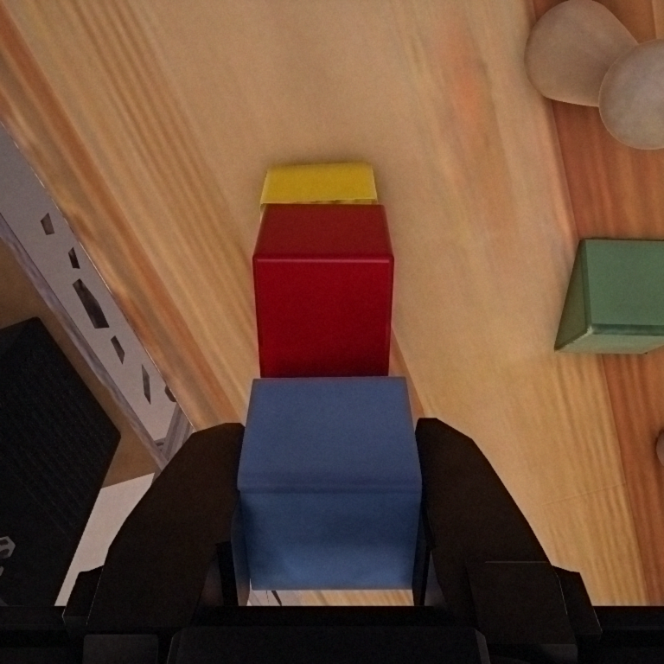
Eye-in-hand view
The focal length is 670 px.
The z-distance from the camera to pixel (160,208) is 19cm.
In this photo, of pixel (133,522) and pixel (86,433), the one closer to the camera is pixel (133,522).
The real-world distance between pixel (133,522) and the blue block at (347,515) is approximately 3cm.
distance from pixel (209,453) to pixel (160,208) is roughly 10cm
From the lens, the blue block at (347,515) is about 11cm away.
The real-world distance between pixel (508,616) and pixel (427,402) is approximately 14cm.
